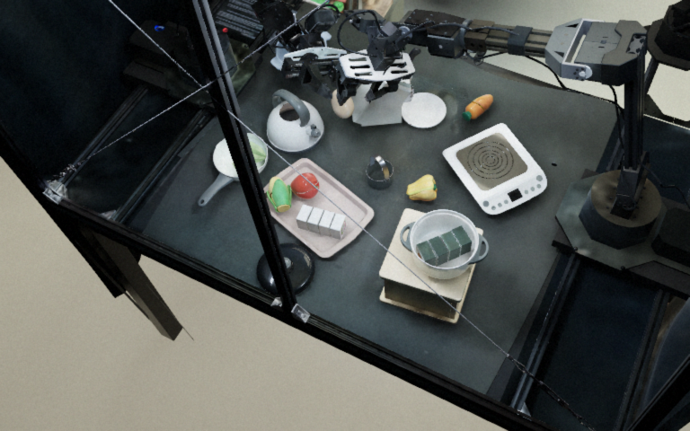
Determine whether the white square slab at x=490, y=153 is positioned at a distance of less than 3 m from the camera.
Yes.
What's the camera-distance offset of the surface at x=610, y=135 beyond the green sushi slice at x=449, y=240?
0.28 m.
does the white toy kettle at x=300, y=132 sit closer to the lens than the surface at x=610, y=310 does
No.
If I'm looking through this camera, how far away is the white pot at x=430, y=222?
1.24 m.
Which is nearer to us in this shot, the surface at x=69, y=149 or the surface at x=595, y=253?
The surface at x=595, y=253.
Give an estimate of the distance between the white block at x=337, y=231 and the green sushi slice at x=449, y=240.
0.25 m.
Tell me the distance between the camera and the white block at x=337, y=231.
1.36 m.
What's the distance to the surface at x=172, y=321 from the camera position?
2.06 m.
